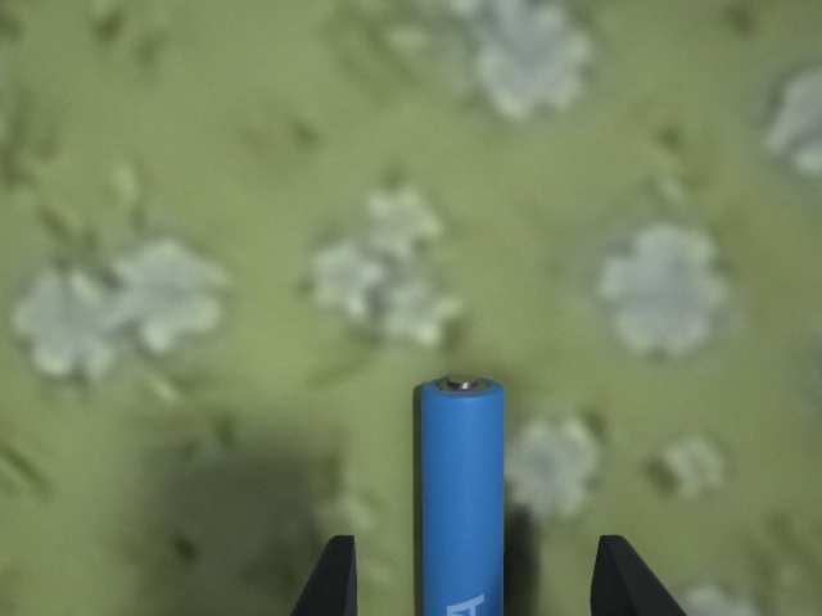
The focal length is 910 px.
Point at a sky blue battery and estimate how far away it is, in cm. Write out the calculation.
Position in the image: (473, 466)
Opposite edges: (422, 495), (503, 495)
Span in the image = 503 - 422 = 81 px
Real span ≈ 1.3 cm
Distance from the camera = focal length · real span / span in the image = 910 · 1.3 / 81 = 14.6 cm
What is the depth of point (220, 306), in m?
0.156
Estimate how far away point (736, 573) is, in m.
0.165
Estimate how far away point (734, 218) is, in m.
0.154
